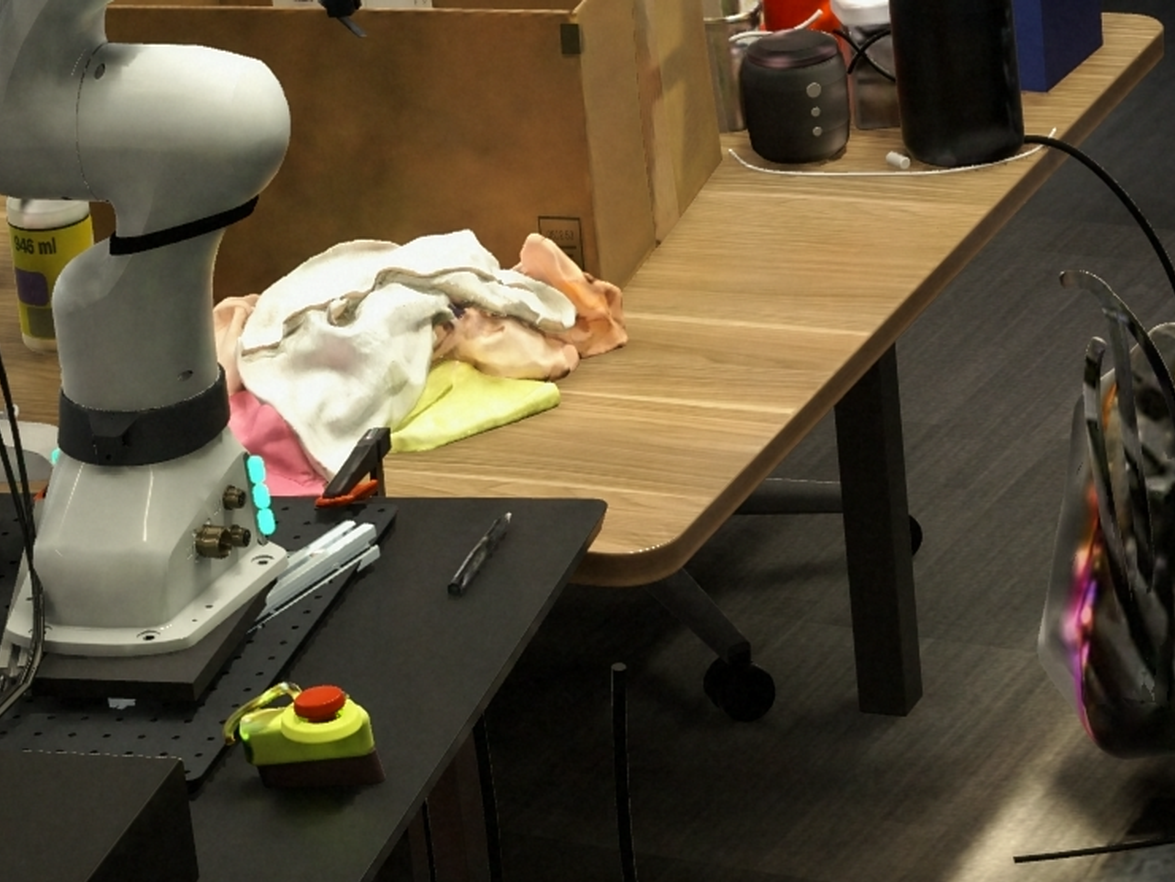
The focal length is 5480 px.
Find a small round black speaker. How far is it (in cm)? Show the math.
Location: (782, 69)
Endpoints: (790, 28), (802, 163)
Apparent size = sqrt((802 - 790)^2 + (163 - 28)^2) = 136 px
Real size ≈ 12.1 cm
Depth = focal length * real size / apparent size = 5480 * 12.1 / 136 = 487.6 cm
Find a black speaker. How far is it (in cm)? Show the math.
Location: (945, 75)
Endpoints: (897, 86), (1019, 75)
Apparent size = sqrt((1019 - 897)^2 + (86 - 75)^2) = 122 px
Real size ≈ 10.6 cm
Depth = focal length * real size / apparent size = 5480 * 10.6 / 122 = 476.1 cm
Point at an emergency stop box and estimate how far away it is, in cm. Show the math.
Location: (304, 728)
Endpoints: (223, 737), (371, 732)
Apparent size = sqrt((371 - 223)^2 + (737 - 732)^2) = 148 px
Real size ≈ 10.2 cm
Depth = focal length * real size / apparent size = 5480 * 10.2 / 148 = 377.7 cm
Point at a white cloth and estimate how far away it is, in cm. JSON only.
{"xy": [342, 329], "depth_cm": 428.2}
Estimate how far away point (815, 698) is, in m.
5.39
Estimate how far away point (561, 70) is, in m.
4.44
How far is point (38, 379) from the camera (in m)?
4.50
